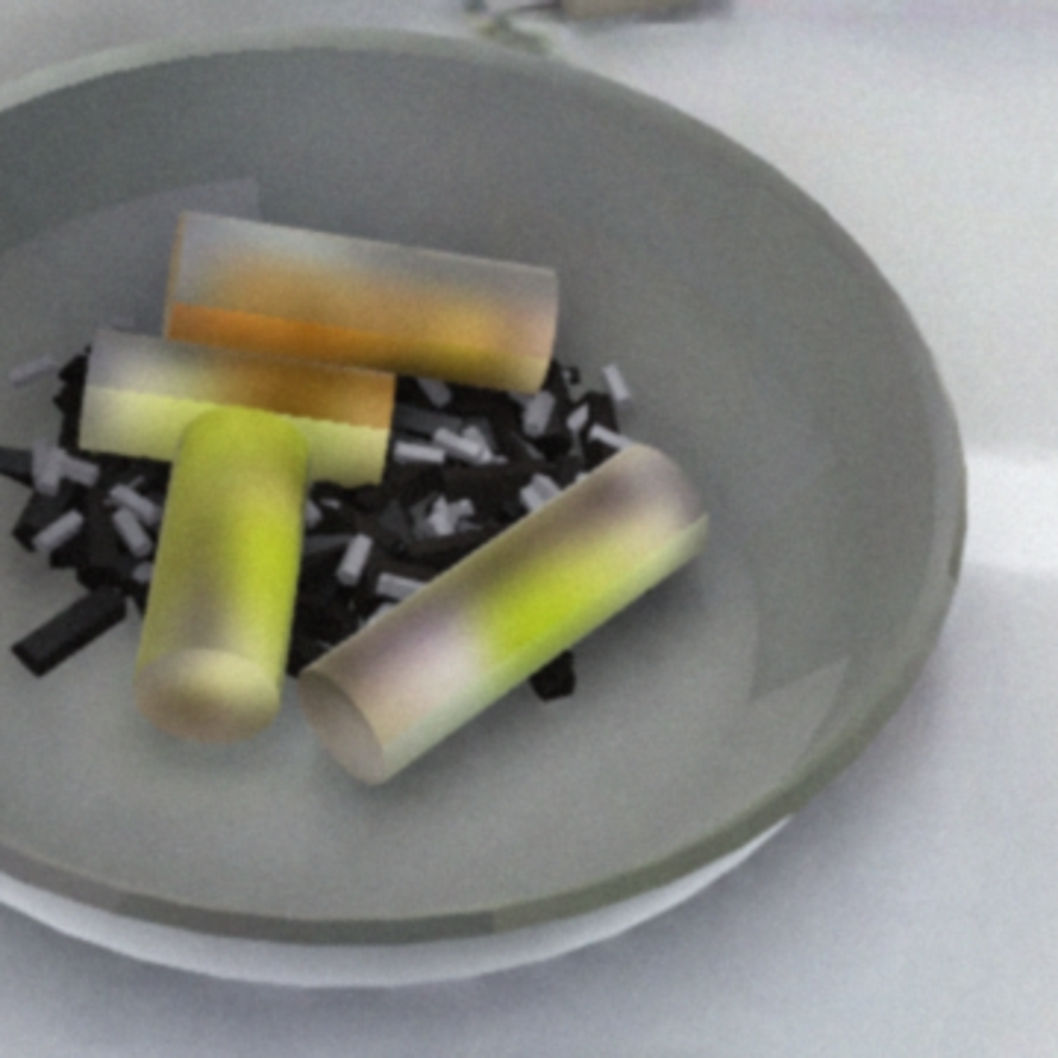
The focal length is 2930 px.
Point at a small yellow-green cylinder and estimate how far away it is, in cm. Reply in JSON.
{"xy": [227, 589], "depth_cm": 21.9}
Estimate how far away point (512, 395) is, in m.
0.249
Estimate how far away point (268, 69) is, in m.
0.245
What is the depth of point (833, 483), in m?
0.236
